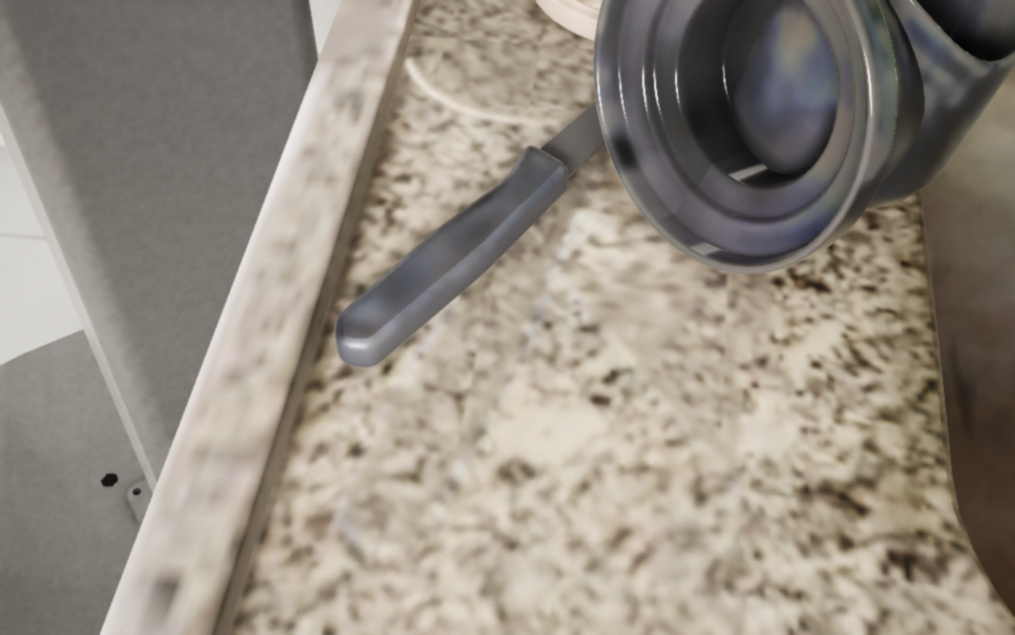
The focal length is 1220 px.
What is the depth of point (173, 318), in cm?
62.0
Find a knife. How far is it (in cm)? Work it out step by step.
Position in the image: (398, 305)
Edges: (455, 216), (495, 261)
Span in pixels = sqrt((495 - 455)^2 + (261 - 216)^2) = 60 px
True span: about 1.8 cm
Distance = focal length * true span / span in pixels = 1220 * 1.8 / 60 = 36.6 cm
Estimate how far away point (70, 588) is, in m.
0.891
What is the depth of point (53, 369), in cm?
102.6
